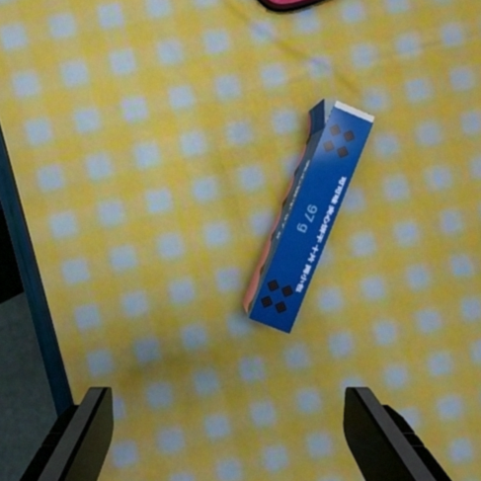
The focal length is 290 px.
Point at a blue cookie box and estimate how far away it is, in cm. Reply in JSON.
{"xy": [338, 144], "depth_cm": 30.2}
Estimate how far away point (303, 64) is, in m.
0.347
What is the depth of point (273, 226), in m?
0.345
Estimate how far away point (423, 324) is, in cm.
35.6
